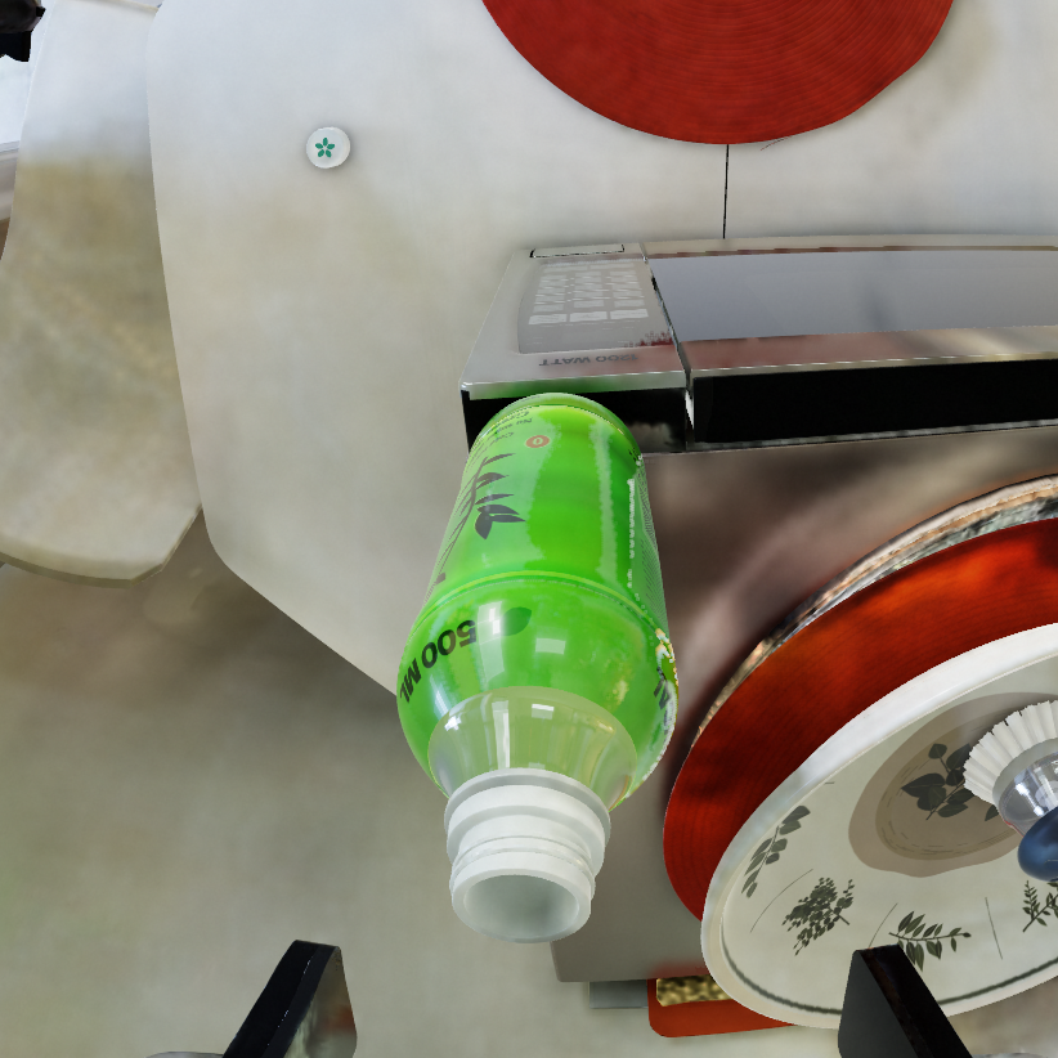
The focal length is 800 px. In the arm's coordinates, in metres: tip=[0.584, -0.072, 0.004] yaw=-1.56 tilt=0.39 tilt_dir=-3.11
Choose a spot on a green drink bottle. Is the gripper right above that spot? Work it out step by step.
Green drink bottle: at (516, 593)
Where the gripper would land: (594, 736)
Offset right in the picture ≈ -0.016 m
Offset up in the picture ≈ 0.018 m
Picture right, in the arm's axes = (cos(yaw), sin(yaw)) = (cos(-1.56), sin(-1.56)) = (0.011, -1.000)
Picture up, in the arm's axes = (-sin(yaw), cos(yaw)) = (1.000, 0.011)
Move = offset right × picture right + offset up × picture up = -0.016 × (0.011, -1.000) + 0.018 × (1.000, 0.011) = (0.018, 0.016) m
Target = tip + move = (0.584, -0.072) + (0.018, 0.016) = (0.602, -0.056) m
Length of the move = √(0.018² + 0.016²) = 0.024 m
Lined up (within 0.02 m)? 0.024 ≥ 0.02, so no
